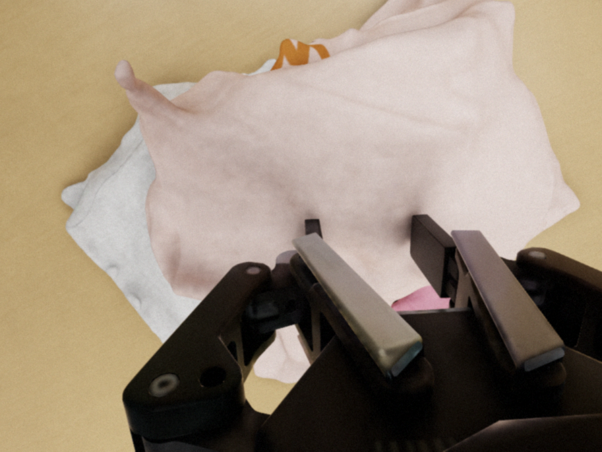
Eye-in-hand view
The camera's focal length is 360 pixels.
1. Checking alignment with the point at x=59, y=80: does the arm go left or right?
Relative to the end effector, the point at x=59, y=80 falls on the left.
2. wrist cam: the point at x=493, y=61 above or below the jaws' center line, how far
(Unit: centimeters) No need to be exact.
In the gripper frame, the vertical correction needed to align with the point at x=493, y=61 is 8 cm up.
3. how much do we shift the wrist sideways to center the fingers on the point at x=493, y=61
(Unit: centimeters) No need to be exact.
For the fingers to line up with the point at x=493, y=61, the hand should shift 5 cm to the right.
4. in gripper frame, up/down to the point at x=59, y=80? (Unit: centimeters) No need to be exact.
The gripper-frame vertical offset from the gripper line to the point at x=59, y=80 comes out to 7 cm up.
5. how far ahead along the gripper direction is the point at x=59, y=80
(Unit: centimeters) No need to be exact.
The approach depth from the fingertips to the point at x=59, y=80 is about 12 cm.
